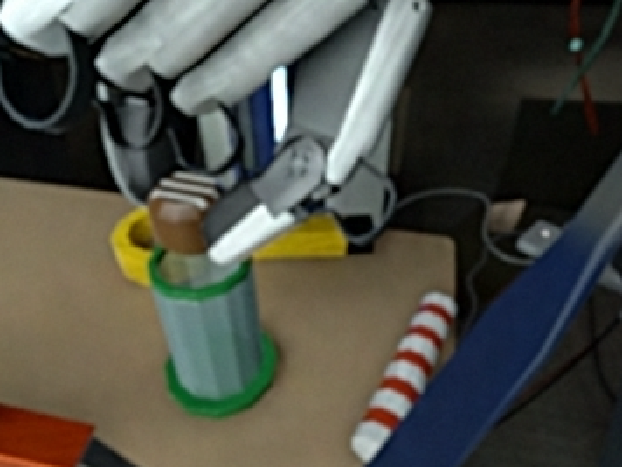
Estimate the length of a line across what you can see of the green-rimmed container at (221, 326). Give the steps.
Real size ≈ 3.7 cm
Edges: (166, 336), (260, 320)
Size in pixels = sqrt((260 - 166)^2 + (336 - 320)^2) = 95 px
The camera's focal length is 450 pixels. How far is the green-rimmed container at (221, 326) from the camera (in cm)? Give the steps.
Distance = focal length * real size / size in pixels = 450 * 3.7 / 95 = 17.5 cm
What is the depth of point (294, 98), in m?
0.127
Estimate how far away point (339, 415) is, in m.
0.190
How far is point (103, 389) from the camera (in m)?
0.203
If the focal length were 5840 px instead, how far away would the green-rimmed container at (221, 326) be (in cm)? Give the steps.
Distance = focal length * real size / size in pixels = 5840 * 3.7 / 95 = 227.5 cm
